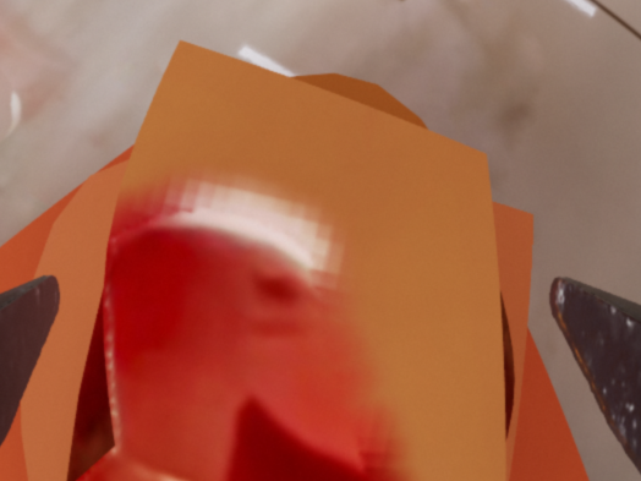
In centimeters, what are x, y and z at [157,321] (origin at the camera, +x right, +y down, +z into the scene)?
(-3.2, 1.6, 12.4)

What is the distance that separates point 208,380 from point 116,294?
0.025m

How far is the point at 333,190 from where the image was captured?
5.28 inches

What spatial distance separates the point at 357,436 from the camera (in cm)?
12.3

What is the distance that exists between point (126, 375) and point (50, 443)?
0.350 ft

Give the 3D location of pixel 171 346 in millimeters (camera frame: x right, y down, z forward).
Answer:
(-29, 21, 123)

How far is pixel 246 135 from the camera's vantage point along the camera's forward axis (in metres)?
0.135

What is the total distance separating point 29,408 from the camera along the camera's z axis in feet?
0.665

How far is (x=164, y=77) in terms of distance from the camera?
0.137 m

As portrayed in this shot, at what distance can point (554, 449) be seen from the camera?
0.265 meters

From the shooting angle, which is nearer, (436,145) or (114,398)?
(114,398)

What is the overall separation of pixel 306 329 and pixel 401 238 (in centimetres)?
2.8

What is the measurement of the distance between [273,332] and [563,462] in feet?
0.657

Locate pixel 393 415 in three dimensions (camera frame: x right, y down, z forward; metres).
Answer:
(0.015, 0.035, 0.124)

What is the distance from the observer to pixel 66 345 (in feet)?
0.687

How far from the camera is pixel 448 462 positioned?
0.123 metres

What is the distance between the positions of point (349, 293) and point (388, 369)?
0.017 meters

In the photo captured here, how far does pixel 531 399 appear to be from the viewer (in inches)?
10.61

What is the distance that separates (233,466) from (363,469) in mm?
26
